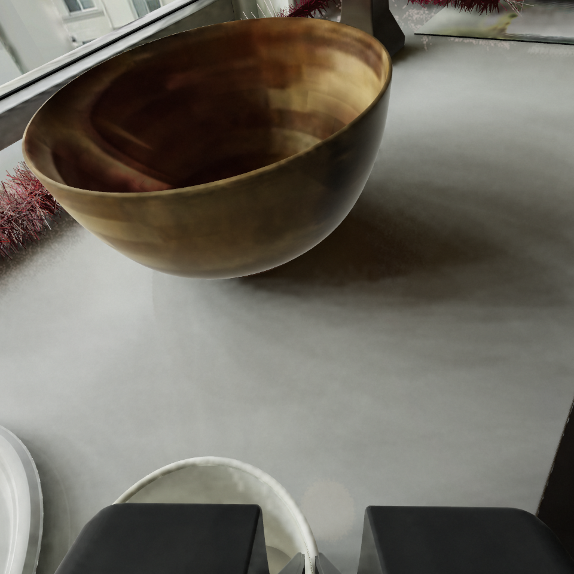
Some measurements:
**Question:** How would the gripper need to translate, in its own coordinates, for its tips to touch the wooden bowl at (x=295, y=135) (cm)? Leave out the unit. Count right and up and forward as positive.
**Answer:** -1.4, 17.1, 39.2

